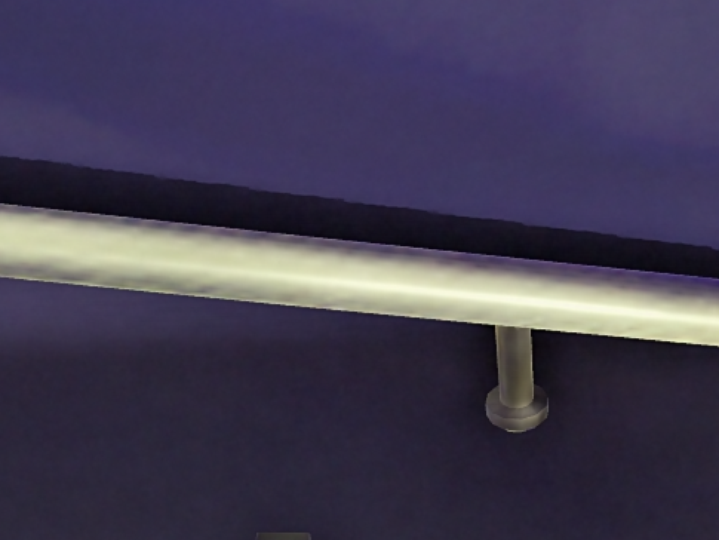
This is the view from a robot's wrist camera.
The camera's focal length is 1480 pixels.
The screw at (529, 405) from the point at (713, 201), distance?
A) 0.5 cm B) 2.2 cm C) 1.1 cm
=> B) 2.2 cm
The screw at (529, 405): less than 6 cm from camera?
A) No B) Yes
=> A) No
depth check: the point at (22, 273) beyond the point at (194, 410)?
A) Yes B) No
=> B) No
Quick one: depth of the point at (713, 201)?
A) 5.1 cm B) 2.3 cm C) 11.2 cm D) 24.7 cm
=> C) 11.2 cm
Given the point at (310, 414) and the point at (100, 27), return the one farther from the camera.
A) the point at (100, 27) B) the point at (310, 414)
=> B) the point at (310, 414)
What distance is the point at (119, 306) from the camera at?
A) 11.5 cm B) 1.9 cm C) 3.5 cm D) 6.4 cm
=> A) 11.5 cm
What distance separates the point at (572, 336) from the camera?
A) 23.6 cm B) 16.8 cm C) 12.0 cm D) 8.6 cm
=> C) 12.0 cm
